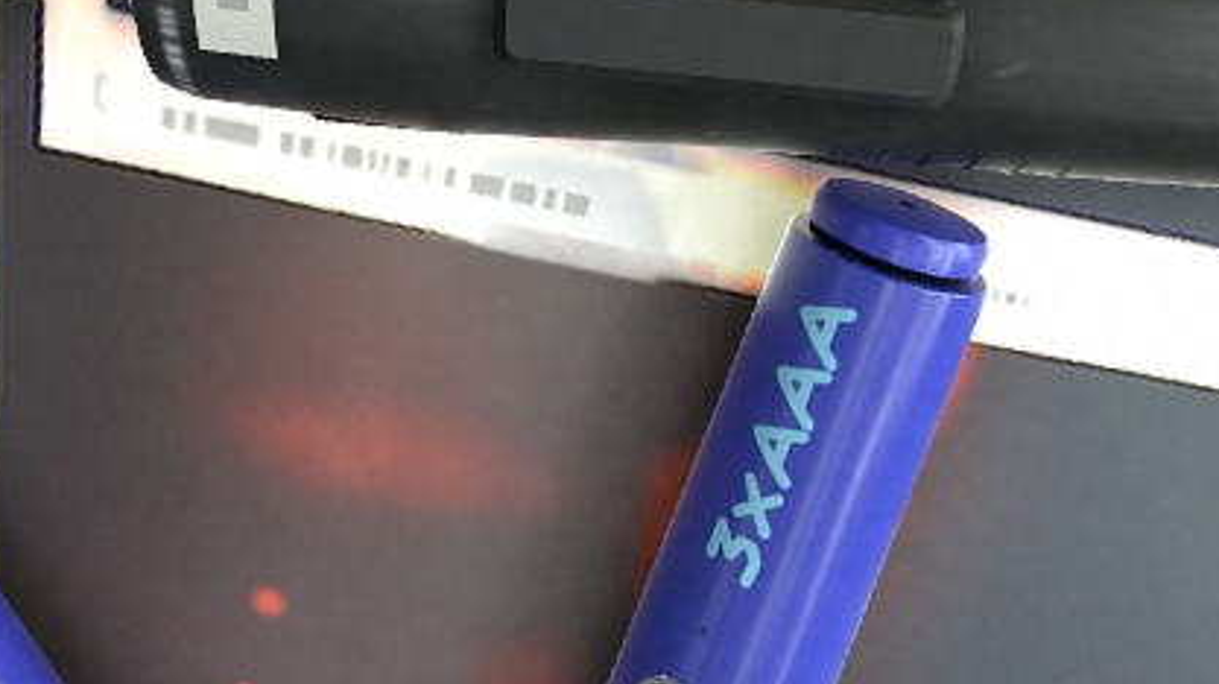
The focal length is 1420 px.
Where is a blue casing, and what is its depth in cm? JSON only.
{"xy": [840, 279], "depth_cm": 20.5}
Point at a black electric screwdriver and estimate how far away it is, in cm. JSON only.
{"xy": [571, 24], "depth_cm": 17.6}
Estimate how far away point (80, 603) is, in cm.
26.9
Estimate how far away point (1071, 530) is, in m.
0.26
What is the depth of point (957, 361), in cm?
21.5
